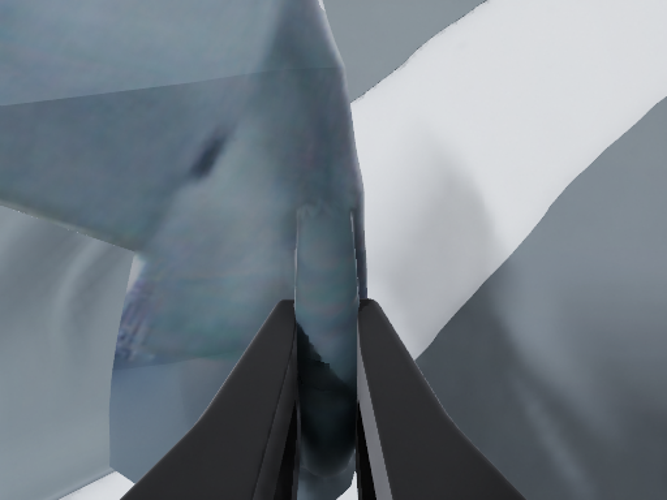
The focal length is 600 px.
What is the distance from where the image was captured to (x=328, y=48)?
8.2 cm

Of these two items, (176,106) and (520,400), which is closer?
(176,106)

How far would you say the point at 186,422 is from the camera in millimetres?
97

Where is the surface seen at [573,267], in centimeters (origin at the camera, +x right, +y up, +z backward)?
(8.9, -0.6, -22.3)

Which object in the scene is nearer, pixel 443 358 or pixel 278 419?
pixel 278 419

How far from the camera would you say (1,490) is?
0.21m

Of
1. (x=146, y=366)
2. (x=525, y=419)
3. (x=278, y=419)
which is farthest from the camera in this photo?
(x=525, y=419)

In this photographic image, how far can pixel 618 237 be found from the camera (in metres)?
0.22

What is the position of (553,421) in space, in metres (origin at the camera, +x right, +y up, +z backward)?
(0.079, -0.061, -0.216)

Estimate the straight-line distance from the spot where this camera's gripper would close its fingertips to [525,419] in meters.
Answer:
0.15

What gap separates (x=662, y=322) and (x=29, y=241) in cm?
22.9

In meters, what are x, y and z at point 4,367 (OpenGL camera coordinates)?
(-0.117, -0.042, -0.215)

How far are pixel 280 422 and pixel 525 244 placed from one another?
17.6 centimetres

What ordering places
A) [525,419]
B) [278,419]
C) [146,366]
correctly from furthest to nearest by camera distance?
[525,419] > [146,366] > [278,419]

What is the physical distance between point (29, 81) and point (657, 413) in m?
0.22

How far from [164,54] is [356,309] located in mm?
42

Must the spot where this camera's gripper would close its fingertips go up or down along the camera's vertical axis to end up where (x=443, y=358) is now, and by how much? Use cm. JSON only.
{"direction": "down", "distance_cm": 2.7}

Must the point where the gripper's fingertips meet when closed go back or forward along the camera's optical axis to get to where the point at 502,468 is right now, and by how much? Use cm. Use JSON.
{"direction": "forward", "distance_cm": 11.7}

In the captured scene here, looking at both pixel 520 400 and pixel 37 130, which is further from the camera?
pixel 520 400

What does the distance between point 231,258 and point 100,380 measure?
0.491ft

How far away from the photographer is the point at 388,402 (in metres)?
0.06

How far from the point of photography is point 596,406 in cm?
21.7

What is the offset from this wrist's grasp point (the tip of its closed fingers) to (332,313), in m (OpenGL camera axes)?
(0.001, 0.004, 0.015)

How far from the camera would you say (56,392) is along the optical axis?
0.703ft

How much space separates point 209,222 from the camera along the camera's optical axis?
0.09 m

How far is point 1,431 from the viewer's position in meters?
0.21

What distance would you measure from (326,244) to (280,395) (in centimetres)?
2.5
